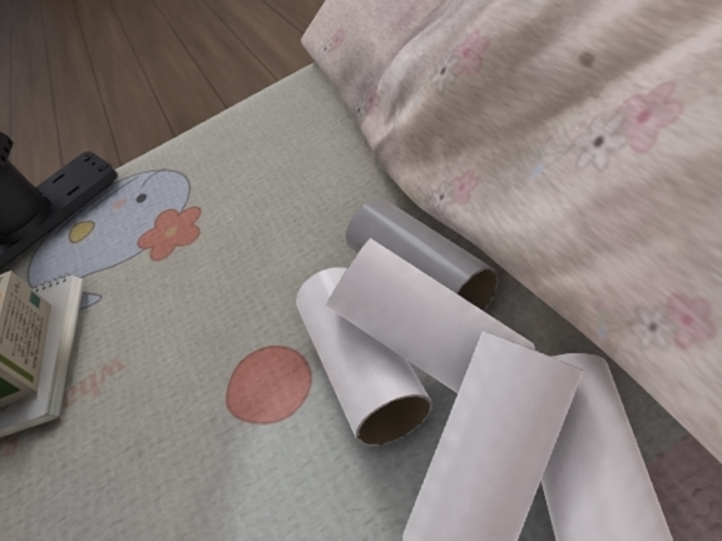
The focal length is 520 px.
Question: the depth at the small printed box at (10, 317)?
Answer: 35.6cm

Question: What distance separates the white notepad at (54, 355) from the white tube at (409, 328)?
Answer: 27.8cm

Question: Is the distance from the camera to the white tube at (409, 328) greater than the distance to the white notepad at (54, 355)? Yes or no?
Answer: No

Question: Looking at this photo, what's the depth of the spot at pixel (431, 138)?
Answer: 34.5cm

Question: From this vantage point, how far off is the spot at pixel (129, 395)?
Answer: 35.1cm

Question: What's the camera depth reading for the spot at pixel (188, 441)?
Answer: 31.6cm

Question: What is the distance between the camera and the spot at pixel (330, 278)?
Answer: 31.2cm

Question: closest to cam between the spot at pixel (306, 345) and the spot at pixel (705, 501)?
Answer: The spot at pixel (705, 501)

